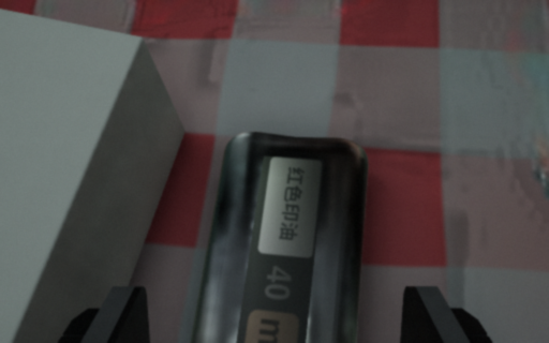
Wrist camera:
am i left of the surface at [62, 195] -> no
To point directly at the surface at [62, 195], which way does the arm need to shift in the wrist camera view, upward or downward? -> Needs to go up.
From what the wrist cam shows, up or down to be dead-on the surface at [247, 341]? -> Down, in the image.
